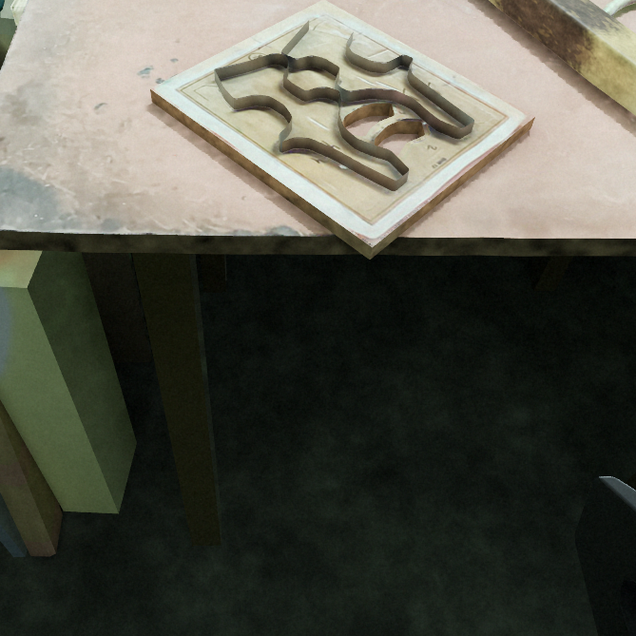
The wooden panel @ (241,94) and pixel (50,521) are 112 cm apart.
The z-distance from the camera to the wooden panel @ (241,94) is 59 cm.
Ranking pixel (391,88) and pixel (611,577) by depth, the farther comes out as pixel (391,88).
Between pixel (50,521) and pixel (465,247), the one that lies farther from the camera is pixel (50,521).
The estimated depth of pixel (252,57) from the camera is 63 cm.
